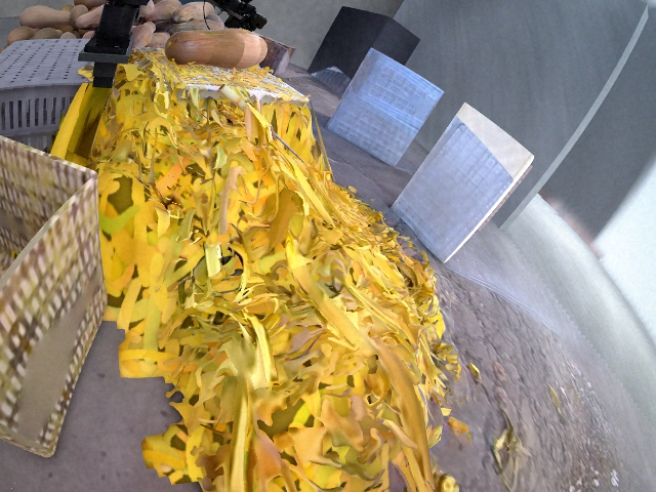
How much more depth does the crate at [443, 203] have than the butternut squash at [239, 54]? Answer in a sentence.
My estimate is 46.1 cm.

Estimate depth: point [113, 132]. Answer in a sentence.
Point [113, 132] sits about 43.7 cm away.

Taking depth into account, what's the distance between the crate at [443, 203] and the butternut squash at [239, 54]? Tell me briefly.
Somewhere around 93.3 cm.

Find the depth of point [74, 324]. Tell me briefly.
28.6 cm from the camera.

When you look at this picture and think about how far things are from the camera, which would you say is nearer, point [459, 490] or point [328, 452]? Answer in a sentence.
Point [328, 452] is closer to the camera.

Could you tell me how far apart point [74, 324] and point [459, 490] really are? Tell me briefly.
~83.1 cm

